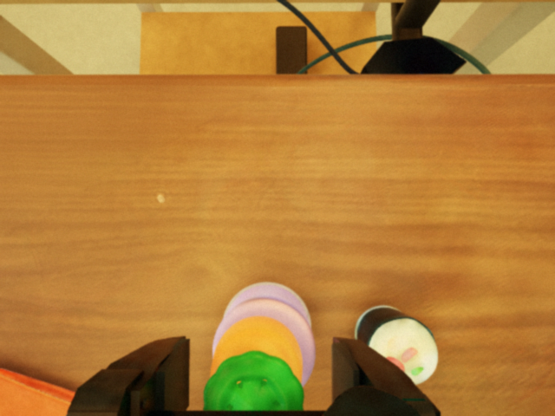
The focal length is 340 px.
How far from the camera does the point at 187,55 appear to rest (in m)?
0.79

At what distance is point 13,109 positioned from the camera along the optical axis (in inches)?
7.94

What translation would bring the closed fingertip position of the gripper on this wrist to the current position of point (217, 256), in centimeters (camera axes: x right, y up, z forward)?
(-2.8, 3.2, 6.6)

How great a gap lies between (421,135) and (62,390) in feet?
0.81

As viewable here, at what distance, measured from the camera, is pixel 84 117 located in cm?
20.2

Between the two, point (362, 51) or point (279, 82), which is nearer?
point (279, 82)

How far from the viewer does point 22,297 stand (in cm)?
19.2

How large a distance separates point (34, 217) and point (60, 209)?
0.051ft

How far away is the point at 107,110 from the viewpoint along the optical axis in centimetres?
20.2

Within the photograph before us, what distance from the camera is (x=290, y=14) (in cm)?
79.8

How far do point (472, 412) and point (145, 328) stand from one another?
0.19 metres

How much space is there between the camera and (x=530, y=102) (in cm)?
20.3

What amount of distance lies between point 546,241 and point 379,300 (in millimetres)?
103

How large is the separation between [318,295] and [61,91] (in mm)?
193

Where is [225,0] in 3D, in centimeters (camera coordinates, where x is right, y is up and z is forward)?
(-3.5, 14.2, 23.3)

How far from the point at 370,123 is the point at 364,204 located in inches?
1.90

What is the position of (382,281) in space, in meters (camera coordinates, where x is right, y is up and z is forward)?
(0.060, -0.042, 0.194)

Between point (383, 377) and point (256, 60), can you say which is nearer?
point (383, 377)

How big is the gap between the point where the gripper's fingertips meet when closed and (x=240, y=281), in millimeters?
69

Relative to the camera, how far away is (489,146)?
20.1 cm

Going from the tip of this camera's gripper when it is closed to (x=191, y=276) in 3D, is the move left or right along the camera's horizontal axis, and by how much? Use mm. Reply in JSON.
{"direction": "left", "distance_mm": 43}

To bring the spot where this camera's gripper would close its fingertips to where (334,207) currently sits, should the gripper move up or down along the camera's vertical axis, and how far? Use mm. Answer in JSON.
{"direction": "up", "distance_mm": 60}

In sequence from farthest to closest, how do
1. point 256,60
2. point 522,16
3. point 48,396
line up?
point 256,60
point 522,16
point 48,396

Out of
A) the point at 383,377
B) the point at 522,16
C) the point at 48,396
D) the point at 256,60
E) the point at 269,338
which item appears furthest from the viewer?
the point at 256,60

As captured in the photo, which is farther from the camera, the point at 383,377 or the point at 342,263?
the point at 342,263

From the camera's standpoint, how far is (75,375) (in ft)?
0.62

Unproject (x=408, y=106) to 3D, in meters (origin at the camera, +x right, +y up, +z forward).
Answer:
(0.078, 0.061, 0.203)
